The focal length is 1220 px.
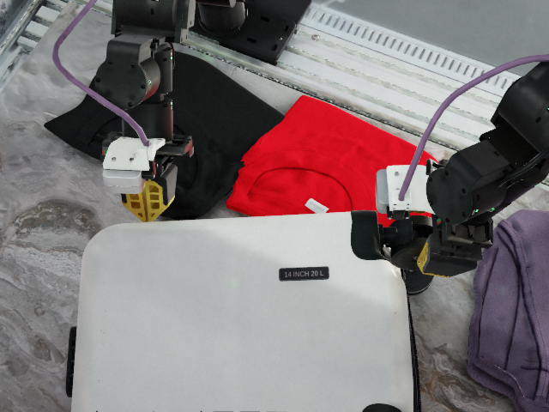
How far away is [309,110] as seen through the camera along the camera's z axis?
164.1 cm

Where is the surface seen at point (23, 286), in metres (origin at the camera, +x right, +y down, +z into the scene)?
(-0.321, 0.102, 1.563)

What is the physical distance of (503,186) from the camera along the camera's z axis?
1186mm

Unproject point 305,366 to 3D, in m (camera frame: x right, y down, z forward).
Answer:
(0.032, 0.166, 1.266)

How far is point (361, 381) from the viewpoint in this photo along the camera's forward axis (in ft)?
4.115

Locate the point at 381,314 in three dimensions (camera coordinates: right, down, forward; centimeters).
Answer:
(11.2, 11.4, 128.8)

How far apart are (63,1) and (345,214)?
674mm

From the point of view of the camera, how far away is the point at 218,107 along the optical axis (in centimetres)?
165.0

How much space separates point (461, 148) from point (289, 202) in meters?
0.252

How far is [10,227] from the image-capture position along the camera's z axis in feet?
5.268

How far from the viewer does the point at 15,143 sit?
166.7 centimetres

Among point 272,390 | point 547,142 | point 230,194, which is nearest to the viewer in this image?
point 547,142

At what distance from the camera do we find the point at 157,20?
1.336m

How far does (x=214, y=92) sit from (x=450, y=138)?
0.324m

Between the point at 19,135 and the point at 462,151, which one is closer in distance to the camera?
the point at 462,151

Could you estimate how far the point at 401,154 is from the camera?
1599 mm

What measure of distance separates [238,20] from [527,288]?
0.549m

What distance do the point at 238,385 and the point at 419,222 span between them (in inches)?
11.00

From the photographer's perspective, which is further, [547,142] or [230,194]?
[230,194]

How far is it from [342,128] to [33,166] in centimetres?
41.8

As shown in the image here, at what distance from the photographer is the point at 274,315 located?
1295mm

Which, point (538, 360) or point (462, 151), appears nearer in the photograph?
point (462, 151)

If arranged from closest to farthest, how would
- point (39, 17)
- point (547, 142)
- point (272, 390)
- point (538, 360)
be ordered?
1. point (547, 142)
2. point (272, 390)
3. point (538, 360)
4. point (39, 17)
